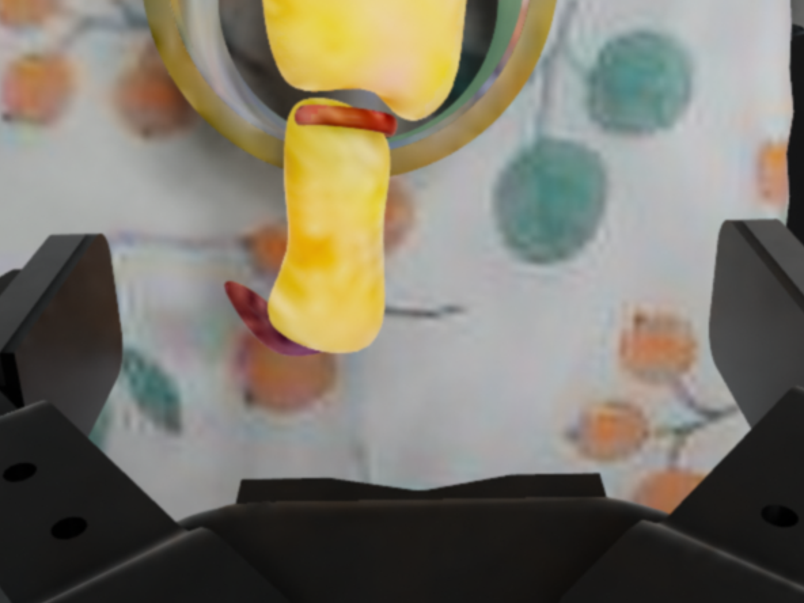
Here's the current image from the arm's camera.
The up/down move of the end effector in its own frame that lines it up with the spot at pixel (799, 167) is 0.09 m down.
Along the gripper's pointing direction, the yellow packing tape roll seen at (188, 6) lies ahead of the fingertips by 0.10 m.
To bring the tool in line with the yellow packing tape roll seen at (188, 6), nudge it left.
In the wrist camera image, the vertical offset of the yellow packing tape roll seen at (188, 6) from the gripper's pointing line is 0.02 m up.
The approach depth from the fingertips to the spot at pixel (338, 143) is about 0.07 m.
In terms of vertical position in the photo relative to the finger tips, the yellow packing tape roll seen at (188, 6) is further up.
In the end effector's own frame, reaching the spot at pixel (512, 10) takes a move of 0.02 m right, 0.02 m up and 0.11 m forward.
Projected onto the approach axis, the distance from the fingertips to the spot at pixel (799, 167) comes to 0.32 m.
